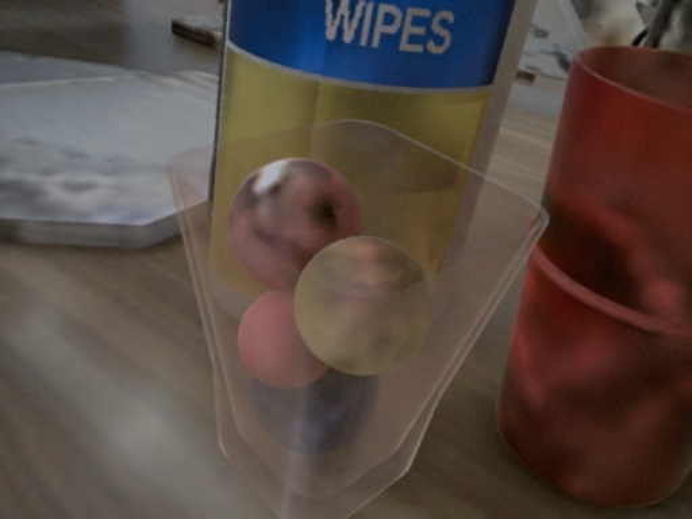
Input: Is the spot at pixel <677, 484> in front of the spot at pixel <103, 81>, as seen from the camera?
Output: yes
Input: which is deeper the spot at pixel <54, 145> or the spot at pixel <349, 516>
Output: spot at pixel <54, 145>
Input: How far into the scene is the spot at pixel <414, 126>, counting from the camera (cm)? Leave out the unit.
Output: 22.2
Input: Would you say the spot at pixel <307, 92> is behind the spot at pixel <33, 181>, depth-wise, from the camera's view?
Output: no
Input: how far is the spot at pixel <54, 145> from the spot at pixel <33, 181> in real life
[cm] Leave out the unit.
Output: 4.7
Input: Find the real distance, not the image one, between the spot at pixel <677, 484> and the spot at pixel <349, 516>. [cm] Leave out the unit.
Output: 11.0
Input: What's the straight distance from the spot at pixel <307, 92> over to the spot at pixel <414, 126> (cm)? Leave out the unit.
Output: 3.7
